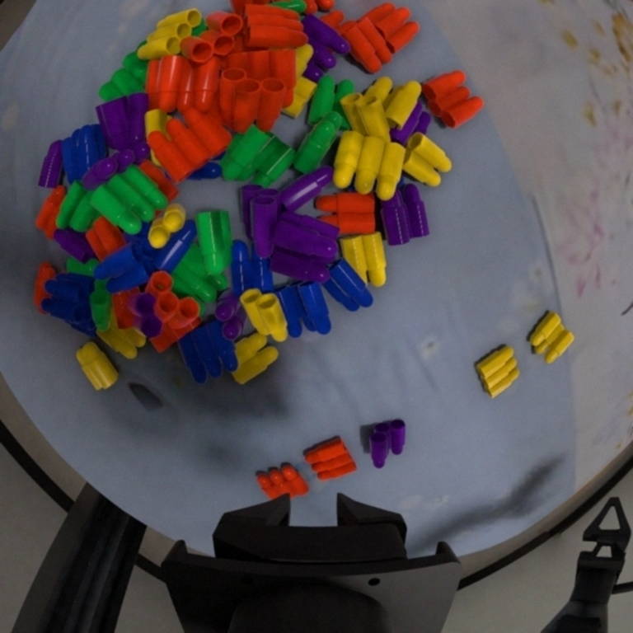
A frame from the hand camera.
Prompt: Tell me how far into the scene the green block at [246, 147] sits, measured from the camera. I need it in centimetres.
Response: The camera is 16.7 cm from the green block at [246, 147].

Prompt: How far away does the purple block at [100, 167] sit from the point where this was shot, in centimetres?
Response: The depth is 14.0 cm.

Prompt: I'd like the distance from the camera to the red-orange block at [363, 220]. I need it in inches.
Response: Its depth is about 7.9 in.

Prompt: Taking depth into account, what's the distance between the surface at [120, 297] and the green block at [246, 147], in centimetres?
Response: Approximately 13.2 cm.

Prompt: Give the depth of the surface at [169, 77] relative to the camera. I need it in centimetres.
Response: Its depth is about 13.9 cm.

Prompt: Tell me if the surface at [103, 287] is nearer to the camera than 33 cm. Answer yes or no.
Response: Yes

